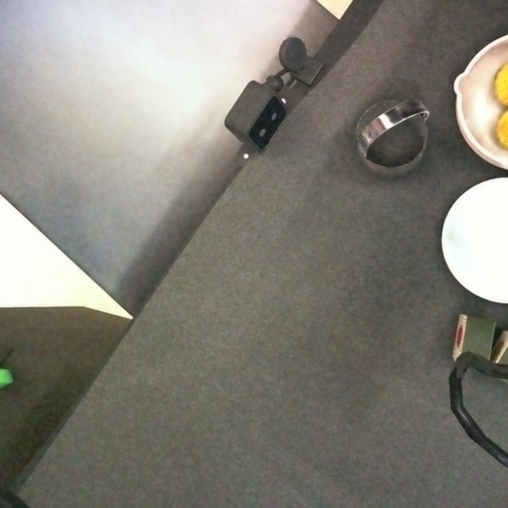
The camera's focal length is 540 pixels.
The grey metal container: how wide?
Answer:
Around 5.9 cm across.
What's the distance to the green toy seen at (6, 377) from the camera position?
Answer:
Maybe 70.5 cm.
distance camera the grey metal container
Answer:
That's 39.1 cm.
